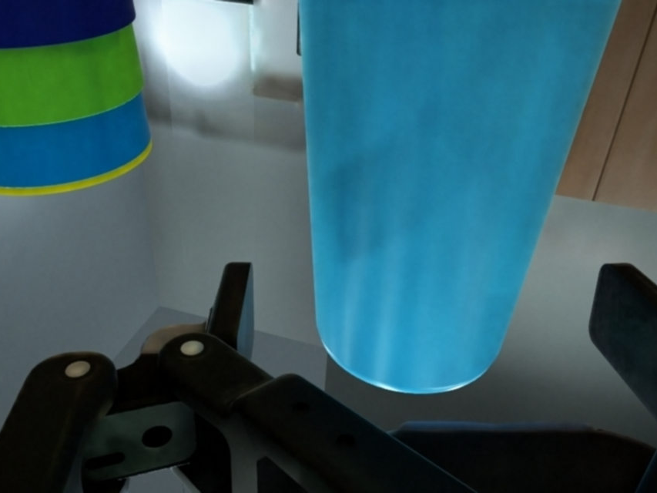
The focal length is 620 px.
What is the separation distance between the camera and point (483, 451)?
0.089m

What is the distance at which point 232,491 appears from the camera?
0.319ft

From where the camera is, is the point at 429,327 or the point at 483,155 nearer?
the point at 483,155

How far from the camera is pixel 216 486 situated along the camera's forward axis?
10.9 cm

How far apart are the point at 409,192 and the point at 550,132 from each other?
0.031 m

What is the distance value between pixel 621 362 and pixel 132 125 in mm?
211

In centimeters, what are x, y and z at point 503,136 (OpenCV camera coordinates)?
(3.4, -2.1, 12.2)

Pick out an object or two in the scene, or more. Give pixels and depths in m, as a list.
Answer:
- green cup [67,67]: 0.230 m

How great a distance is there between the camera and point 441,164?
0.125 metres

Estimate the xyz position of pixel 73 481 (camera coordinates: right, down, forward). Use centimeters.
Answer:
(-3.5, 3.2, 8.4)

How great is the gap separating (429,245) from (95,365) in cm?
7.3

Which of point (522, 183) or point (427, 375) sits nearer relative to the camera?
point (522, 183)

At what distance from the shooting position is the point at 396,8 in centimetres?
11.0

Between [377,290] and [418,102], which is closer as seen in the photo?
[418,102]

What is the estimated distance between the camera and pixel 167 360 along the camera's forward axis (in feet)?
0.347

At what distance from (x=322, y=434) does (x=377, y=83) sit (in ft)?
0.225

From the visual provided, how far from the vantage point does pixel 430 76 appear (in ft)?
0.377

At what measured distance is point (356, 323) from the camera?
0.159m
